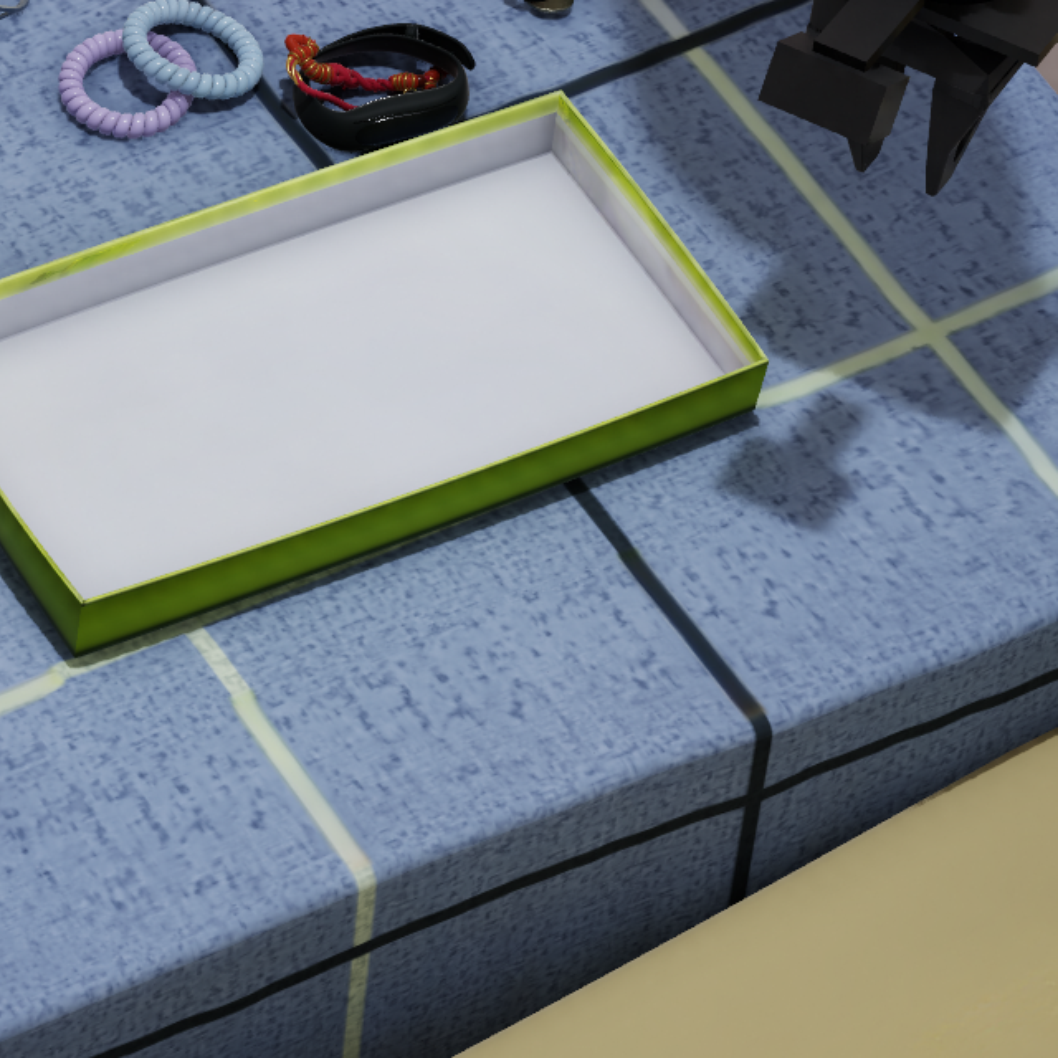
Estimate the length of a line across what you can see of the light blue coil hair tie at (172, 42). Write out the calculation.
True span ≈ 5.6 cm
Endpoints: (124, 26), (262, 72)
Span in pixels = √((262 - 124)² + (72 - 26)²) = 145 px
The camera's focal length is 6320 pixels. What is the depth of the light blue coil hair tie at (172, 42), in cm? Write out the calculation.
Distance from the camera = focal length · true span / span in pixels = 6320 · 5.6 / 145 = 244.1 cm
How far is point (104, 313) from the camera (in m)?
2.351
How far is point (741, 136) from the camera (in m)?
2.432
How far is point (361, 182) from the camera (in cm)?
237.7
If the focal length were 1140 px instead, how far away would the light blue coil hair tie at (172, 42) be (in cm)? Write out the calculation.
Distance from the camera = focal length · true span / span in pixels = 1140 · 5.6 / 145 = 44.0 cm
